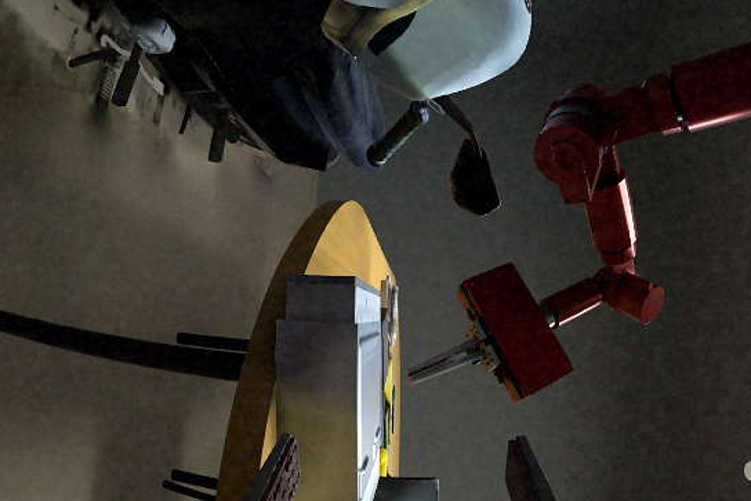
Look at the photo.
* **horizontal and vertical gripper correction for point [547, 151]:** Right 123 mm, then up 125 mm.
* **point [246, 417] left-right offset relative to the gripper:** Left 86 mm.
* **alignment offset from the gripper's centerline to point [609, 126]:** Right 182 mm, then up 150 mm.
* **point [609, 126] approach depth from the jaw tips:** 249 mm.
